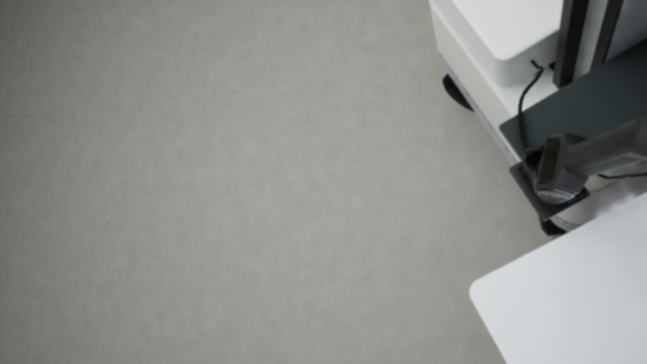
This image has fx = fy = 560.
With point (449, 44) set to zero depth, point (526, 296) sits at -48.1 centimeters.
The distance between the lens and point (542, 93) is 132.6 centimeters.
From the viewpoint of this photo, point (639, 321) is 98.3 centimeters away.
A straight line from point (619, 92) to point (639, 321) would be 42.3 centimeters long.
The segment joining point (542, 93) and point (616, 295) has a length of 52.4 centimeters.
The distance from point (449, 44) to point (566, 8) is 52.1 centimeters.
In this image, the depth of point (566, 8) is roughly 102.3 centimeters.
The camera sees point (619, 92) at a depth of 106.8 centimeters.
